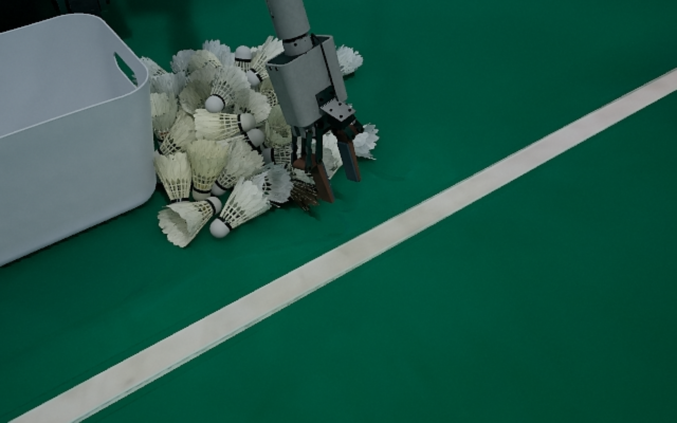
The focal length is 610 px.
Which lies at the greater depth: the surface at [78, 255] or the surface at [648, 83]?
A) the surface at [78, 255]
B) the surface at [648, 83]
B

What's the distance from my viewpoint to the cream shuttlecock seen at [211, 170]?
A) 40 cm
B) 85 cm
B

Depth reading at the surface at [235, 335]?
A) 17 cm
B) 35 cm
C) 8 cm
D) 74 cm
D

Okay, the surface at [579, 5] versus the surface at [29, 213]: which one's closer to the camera?
A) the surface at [29, 213]
B) the surface at [579, 5]
A

please estimate depth for the surface at [235, 316]
A) 75 cm
B) 51 cm
A

